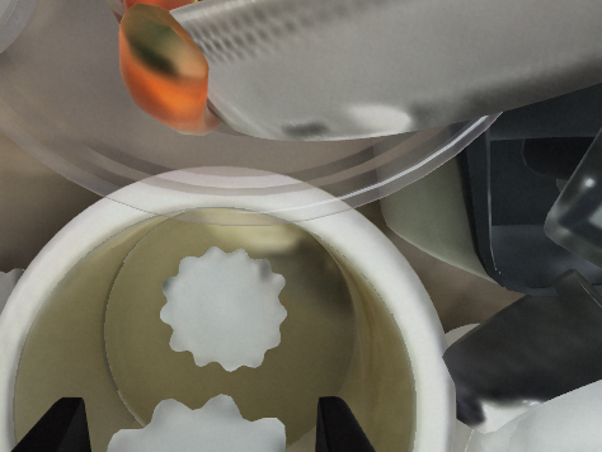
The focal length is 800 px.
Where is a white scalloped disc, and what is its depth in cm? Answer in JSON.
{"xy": [221, 287], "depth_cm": 19.7}
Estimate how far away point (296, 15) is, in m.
0.100
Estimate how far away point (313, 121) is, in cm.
11.1
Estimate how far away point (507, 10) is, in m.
0.085
